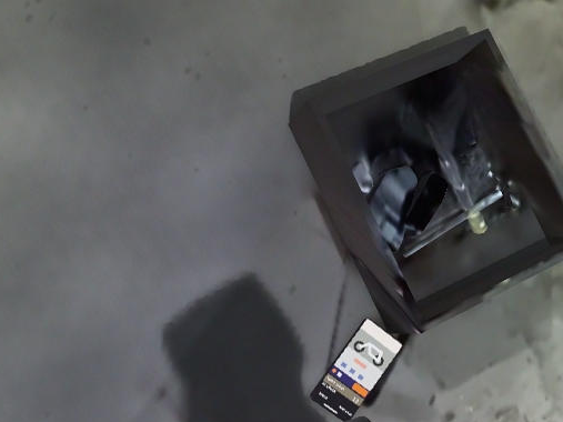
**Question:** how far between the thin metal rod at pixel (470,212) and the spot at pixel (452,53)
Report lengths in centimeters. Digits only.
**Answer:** 22.6

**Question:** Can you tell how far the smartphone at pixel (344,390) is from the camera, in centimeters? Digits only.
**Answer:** 91.8

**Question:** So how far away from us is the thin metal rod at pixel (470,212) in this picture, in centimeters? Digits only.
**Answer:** 96.8

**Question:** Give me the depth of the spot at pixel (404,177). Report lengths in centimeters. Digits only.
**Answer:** 94.7

